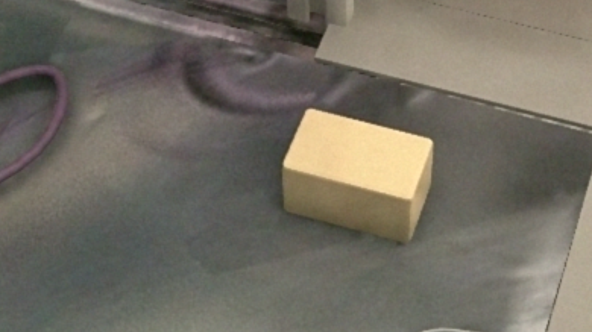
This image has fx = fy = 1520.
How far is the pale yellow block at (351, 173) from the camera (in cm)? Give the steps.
Actual size ≈ 8.4 cm
Endpoints: (285, 157), (428, 193)
Size in pixels = √((428 − 285)² + (193 − 157)²) = 147 px
Depth = focal length × actual size / size in pixels = 1520 × 8.4 / 147 = 86.9 cm
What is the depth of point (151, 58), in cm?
92.5
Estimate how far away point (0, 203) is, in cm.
85.8
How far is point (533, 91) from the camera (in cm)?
91.7
